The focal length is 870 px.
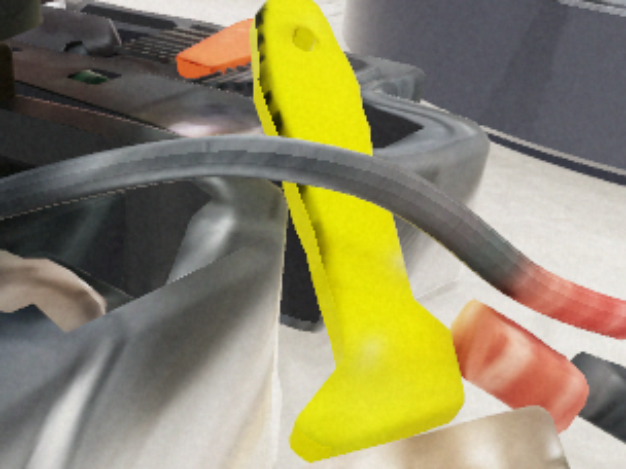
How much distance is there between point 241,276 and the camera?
12.8 centimetres

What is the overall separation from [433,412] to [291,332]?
73 mm

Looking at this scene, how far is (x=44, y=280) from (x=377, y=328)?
0.179 ft

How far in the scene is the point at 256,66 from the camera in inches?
7.25

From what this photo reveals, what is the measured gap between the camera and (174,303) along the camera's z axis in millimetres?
118

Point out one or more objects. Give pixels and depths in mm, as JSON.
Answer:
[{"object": "black cable", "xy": [369, 169], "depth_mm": 119}]

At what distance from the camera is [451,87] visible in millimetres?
297

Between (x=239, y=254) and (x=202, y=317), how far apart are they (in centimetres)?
1.2

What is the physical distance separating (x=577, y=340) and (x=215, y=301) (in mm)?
107

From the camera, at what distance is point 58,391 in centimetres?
10.4

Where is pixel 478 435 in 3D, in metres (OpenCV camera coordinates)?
(0.022, 0.027, 0.121)

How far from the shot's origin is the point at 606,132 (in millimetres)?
264

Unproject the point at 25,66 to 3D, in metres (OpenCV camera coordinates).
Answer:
(-0.080, -0.047, 0.234)

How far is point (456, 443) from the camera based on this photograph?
119 millimetres

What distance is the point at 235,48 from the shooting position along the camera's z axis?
0.870 feet
